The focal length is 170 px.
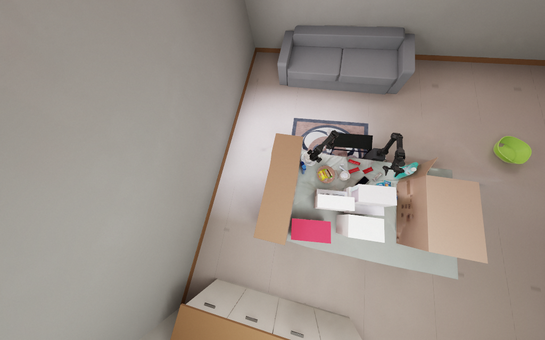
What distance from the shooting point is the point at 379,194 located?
1.59 metres

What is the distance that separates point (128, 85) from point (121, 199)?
33.52 inches

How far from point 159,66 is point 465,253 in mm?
2963

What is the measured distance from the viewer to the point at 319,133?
284.2 cm

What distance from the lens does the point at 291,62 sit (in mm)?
2862

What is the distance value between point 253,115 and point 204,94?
1.14 meters

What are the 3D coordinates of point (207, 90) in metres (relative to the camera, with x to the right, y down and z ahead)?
(-0.818, -0.998, 2.118)

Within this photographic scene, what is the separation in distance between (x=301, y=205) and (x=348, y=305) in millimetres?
1442

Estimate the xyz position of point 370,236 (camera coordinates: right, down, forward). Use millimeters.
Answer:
(856, 586, 1481)

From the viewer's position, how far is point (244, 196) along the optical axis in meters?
2.71

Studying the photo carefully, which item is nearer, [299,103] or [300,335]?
[300,335]

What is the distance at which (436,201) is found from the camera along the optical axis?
1.49 meters

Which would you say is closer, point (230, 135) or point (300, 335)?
point (300, 335)

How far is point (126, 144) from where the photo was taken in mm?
1271

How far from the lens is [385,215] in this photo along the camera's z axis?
1.93 m

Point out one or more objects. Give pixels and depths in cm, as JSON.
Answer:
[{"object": "white carton", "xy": [372, 230], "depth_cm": 149.2}, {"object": "brown carton", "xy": [282, 185], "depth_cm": 167.7}, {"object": "black rectangular panel", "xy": [366, 144], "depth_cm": 236.3}, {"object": "brown cardboard box", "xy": [453, 210], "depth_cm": 146.1}, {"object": "pinkish-red box", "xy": [308, 227], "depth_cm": 165.6}, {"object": "white cardboard box", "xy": [383, 199], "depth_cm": 157.0}]

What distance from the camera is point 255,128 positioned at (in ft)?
9.90

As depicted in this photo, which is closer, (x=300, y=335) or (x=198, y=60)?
(x=300, y=335)
